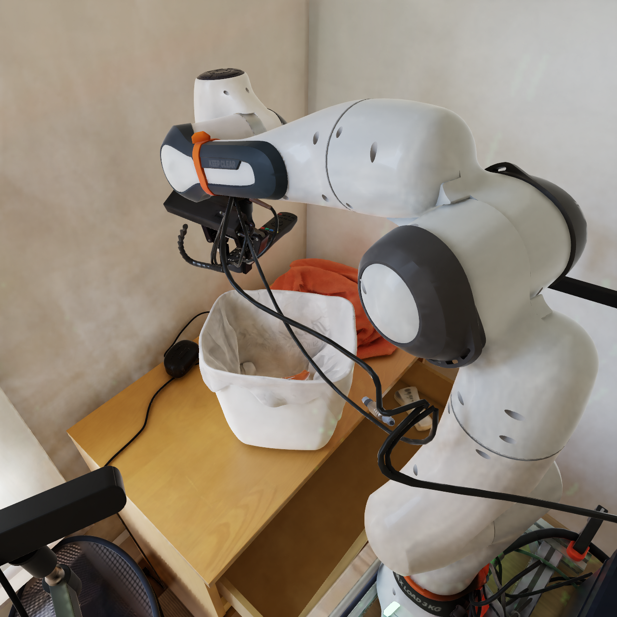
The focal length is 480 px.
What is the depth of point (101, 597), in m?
1.092
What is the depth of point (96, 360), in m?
1.080
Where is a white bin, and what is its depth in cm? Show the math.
Location: (248, 415)
Edges: (223, 412), (335, 428)
Size in pixels = sqrt((335 - 223)^2 + (428 - 412)^2) = 113 px
True size: about 21.5 cm
Depth = focal length * true size / size in pixels = 480 * 21.5 / 113 = 91.3 cm
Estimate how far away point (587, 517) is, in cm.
136.1
